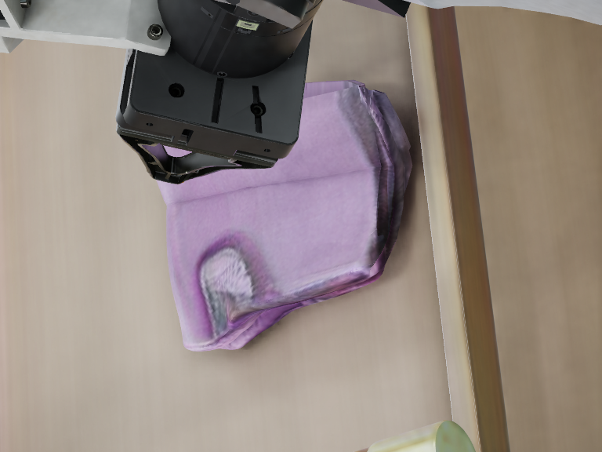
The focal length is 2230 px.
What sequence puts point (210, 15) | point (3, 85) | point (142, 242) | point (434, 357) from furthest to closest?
point (3, 85), point (142, 242), point (434, 357), point (210, 15)

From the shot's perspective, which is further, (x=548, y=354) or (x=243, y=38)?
(x=548, y=354)

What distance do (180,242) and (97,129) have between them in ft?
0.40

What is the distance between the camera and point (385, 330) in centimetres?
96.0

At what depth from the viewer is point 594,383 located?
115.1cm

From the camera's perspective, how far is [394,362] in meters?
0.95

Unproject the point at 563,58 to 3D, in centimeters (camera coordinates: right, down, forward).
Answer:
(14.4, -9.2, 122.6)

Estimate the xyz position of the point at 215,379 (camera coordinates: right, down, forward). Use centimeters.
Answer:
(-3.9, 6.9, 100.8)

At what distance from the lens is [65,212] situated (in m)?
1.10

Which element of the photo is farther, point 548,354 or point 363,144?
point 548,354

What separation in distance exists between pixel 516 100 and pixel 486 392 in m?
0.36

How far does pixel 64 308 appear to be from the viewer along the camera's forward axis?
1077 millimetres

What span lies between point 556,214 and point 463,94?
240 mm

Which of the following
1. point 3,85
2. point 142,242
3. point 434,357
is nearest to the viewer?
point 434,357

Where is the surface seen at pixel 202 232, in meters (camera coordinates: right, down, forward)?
(-0.044, 0.003, 1.001)

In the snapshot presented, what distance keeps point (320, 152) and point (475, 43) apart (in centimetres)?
32.2

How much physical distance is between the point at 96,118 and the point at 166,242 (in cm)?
8.9

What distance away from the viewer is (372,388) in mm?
955

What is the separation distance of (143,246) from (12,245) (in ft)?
0.28

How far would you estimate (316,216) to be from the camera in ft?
3.17

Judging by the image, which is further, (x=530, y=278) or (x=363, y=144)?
(x=530, y=278)

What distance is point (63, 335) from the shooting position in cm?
107.2

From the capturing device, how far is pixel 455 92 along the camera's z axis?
972mm
